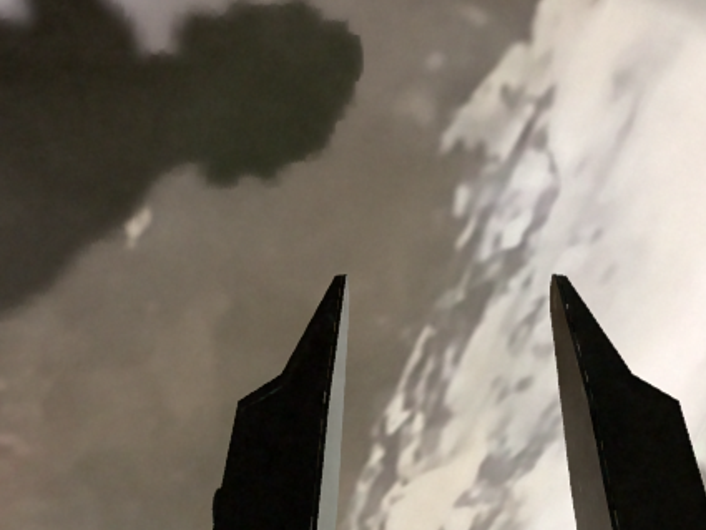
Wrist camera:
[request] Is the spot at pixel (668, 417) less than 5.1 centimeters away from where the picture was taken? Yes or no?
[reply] no
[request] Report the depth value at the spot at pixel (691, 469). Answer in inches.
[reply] 4.3 inches
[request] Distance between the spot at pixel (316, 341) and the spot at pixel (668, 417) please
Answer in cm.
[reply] 4.9 centimeters
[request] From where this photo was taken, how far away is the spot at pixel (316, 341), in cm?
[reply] 13.2 centimeters
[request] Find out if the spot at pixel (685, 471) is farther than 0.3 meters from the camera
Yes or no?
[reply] no
